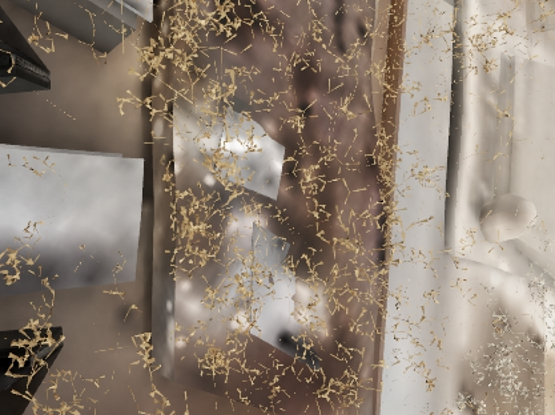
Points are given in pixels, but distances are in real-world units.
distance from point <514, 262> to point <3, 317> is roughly 49.8 centimeters
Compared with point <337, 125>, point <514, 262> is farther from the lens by 23.1 centimeters.
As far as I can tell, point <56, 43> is 17.8 centimeters from the camera.
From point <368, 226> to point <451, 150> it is 20.6 centimeters.
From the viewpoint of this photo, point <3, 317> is 15.8 centimeters away.
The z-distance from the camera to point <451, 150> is 42.1 centimeters.
